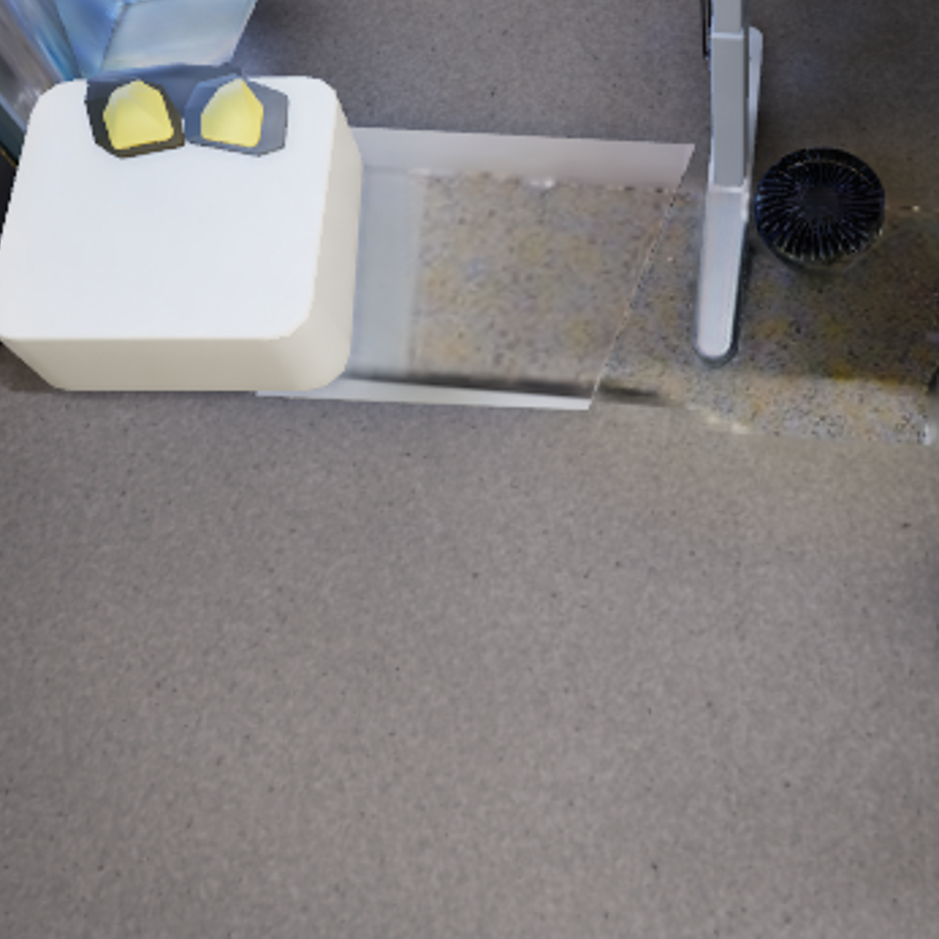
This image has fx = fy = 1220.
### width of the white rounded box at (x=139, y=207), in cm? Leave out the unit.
55

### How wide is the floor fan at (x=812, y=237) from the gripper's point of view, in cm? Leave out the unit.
21

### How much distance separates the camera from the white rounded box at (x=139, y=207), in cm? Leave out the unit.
192

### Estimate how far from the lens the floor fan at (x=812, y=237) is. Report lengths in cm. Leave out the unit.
190

